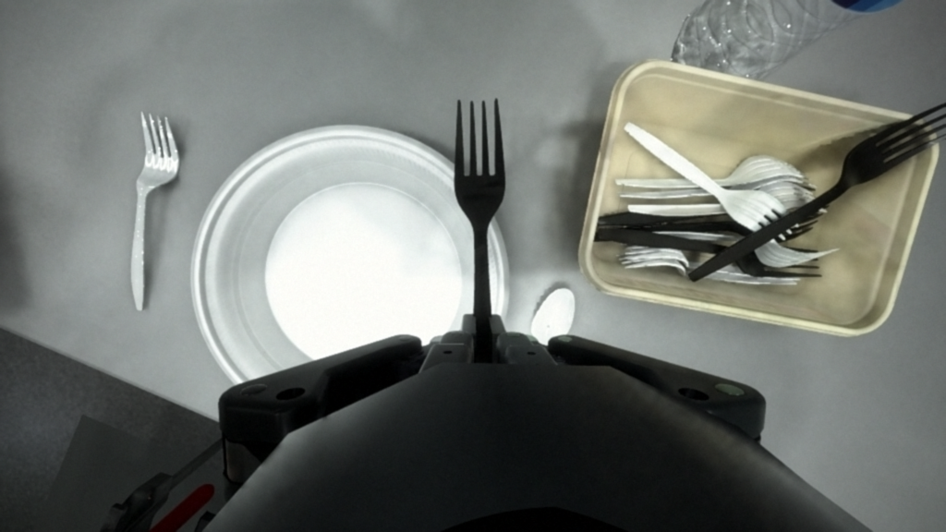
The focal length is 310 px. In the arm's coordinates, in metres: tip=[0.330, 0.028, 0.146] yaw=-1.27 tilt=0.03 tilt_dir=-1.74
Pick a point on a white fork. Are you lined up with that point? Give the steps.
White fork: at (747, 201)
Spot straight below the gripper: (476, 303)
Gap right in the image ≈ 0.196 m
Gap up in the image ≈ 0.076 m
Image right, in the arm's axes = (cos(yaw), sin(yaw)) = (cos(-1.27), sin(-1.27)) = (0.296, -0.955)
Image up, in the arm's axes = (-sin(yaw), cos(yaw)) = (0.955, 0.296)
Move = gap right × image right + gap up × image up = 0.196 × (0.296, -0.955) + 0.076 × (0.955, 0.296) = (0.131, -0.165) m
Goal = tip + move = (0.330, 0.028) + (0.131, -0.165) = (0.461, -0.137) m
Length of the move = √(0.131² + (-0.165)²) = 0.211 m
Lined up (within 0.02 m)? 0.211 ≥ 0.02, so no
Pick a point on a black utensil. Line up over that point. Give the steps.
Black utensil: at (665, 239)
Spot straight below the gripper: (476, 303)
Gap right in the image ≈ 0.144 m
Gap up in the image ≈ 0.049 m
Image right, in the arm's axes = (cos(yaw), sin(yaw)) = (cos(-1.27), sin(-1.27)) = (0.296, -0.955)
Image up, in the arm's axes = (-sin(yaw), cos(yaw)) = (0.955, 0.296)
Move = gap right × image right + gap up × image up = 0.144 × (0.296, -0.955) + 0.049 × (0.955, 0.296) = (0.089, -0.123) m
Goal = tip + move = (0.330, 0.028) + (0.089, -0.123) = (0.419, -0.095) m
Length of the move = √(0.089² + (-0.123)²) = 0.152 m
Already lined up (within 0.02 m)? 0.152 ≥ 0.02, so no
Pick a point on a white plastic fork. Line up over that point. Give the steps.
White plastic fork: at (745, 170)
Spot straight below the gripper: (476, 303)
Gap right in the image ≈ 0.209 m
Gap up in the image ≈ 0.102 m
Image right, in the arm's axes = (cos(yaw), sin(yaw)) = (cos(-1.27), sin(-1.27)) = (0.296, -0.955)
Image up, in the arm's axes = (-sin(yaw), cos(yaw)) = (0.955, 0.296)
Move = gap right × image right + gap up × image up = 0.209 × (0.296, -0.955) + 0.102 × (0.955, 0.296) = (0.159, -0.169) m
Goal = tip + move = (0.330, 0.028) + (0.159, -0.169) = (0.489, -0.141) m
Length of the move = √(0.159² + (-0.169)²) = 0.232 m
Already lined up (within 0.02 m)? 0.232 ≥ 0.02, so no
